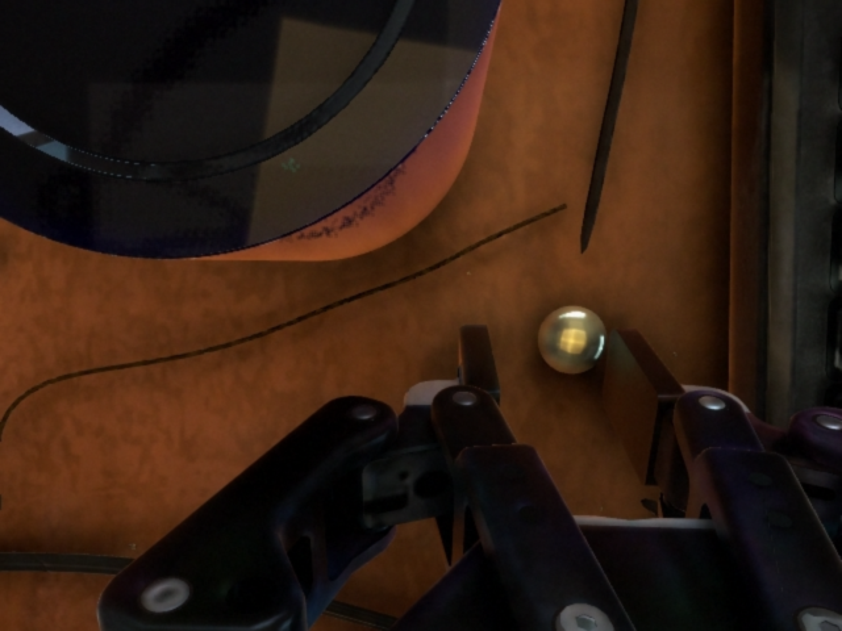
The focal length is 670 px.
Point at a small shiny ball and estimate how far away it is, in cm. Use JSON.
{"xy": [586, 337], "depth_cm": 16.5}
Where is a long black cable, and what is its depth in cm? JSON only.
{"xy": [94, 561], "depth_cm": 17.2}
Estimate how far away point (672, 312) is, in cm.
17.3
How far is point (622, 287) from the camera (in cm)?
17.3
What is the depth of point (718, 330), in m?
0.173
